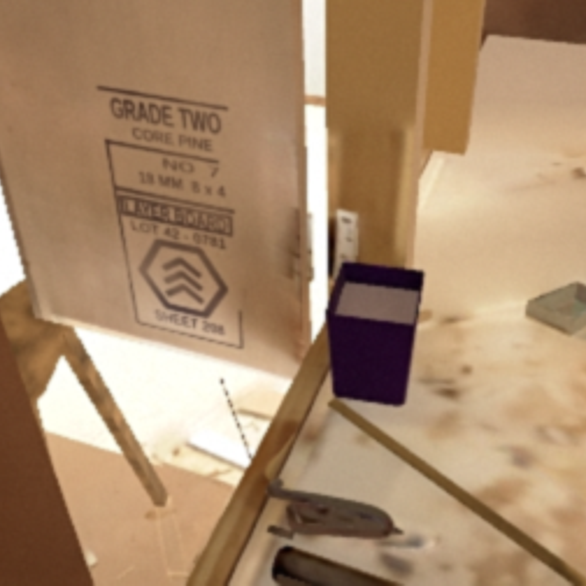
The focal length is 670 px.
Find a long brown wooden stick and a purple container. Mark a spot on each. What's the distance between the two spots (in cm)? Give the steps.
Long brown wooden stick: pixel (394, 445), depth ≈ 54.7 cm
Purple container: pixel (375, 345), depth ≈ 54.4 cm
Gap across the image ≈ 8.4 cm
Depth gap = 54.7 - 54.4 = 0.3 cm
Distance = sqrt(gap across the image^2 + depth gap^2) = sqrt(8.4^2 + 0.3^2) = 8.4 cm
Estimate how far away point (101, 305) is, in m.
0.790
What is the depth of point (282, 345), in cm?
73.1
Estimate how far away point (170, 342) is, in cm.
78.7
